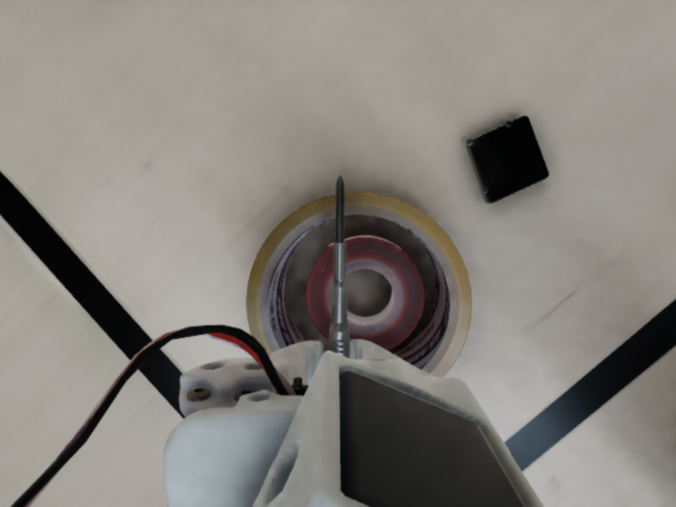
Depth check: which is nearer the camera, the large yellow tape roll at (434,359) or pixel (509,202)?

It looks like the large yellow tape roll at (434,359) is nearer.

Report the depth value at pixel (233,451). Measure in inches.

Depth: 3.4 inches.

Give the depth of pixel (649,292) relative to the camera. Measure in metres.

Somewhere near 0.237 metres.

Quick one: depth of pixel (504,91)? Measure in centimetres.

The camera is 23.2 centimetres from pixel (504,91).

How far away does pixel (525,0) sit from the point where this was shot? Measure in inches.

Maybe 9.0 inches.

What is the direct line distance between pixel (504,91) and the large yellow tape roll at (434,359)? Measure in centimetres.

Roughly 13.2 centimetres.

